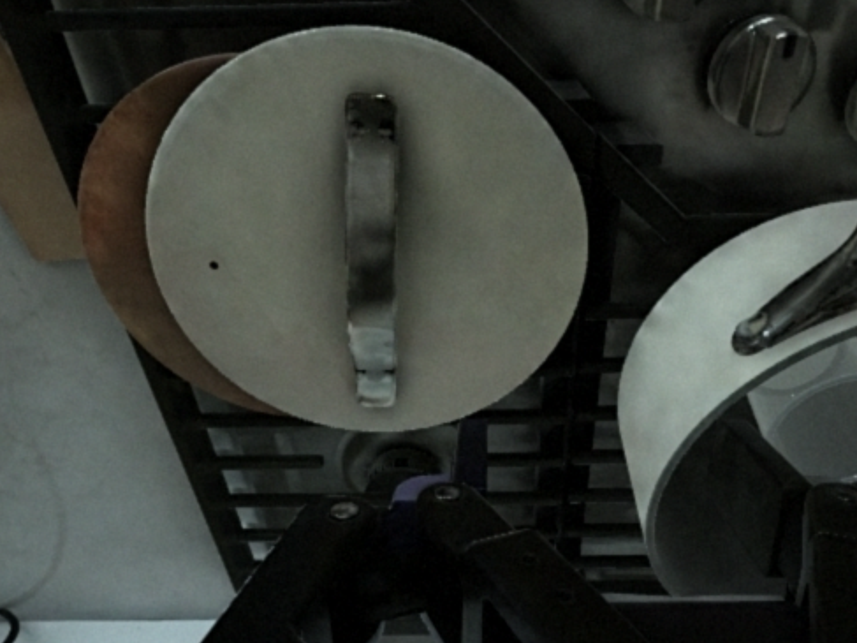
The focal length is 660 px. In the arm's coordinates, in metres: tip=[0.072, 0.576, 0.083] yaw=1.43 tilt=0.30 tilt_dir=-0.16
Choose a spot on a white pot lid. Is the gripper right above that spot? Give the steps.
White pot lid: at (361, 194)
Going straight down, the gripper lands at: (548, 201)
Offset right in the image ≈ -0.078 m
Offset up in the image ≈ 0.011 m
Image right, in the arm's axes = (cos(yaw), sin(yaw)) = (cos(1.43), sin(1.43)) = (0.140, 0.990)
Image up, in the arm's axes = (-sin(yaw), cos(yaw)) = (-0.990, 0.140)
Move = offset right × image right + offset up × image up = -0.078 × (0.140, 0.990) + 0.011 × (-0.990, 0.140) = (-0.022, -0.076) m
Target = tip + move = (0.072, 0.576) + (-0.022, -0.076) = (0.050, 0.500) m
Length of the move = √((-0.022)² + (-0.076)²) = 0.079 m
Lined up (within 0.02 m)? 0.079 ≥ 0.02, so no
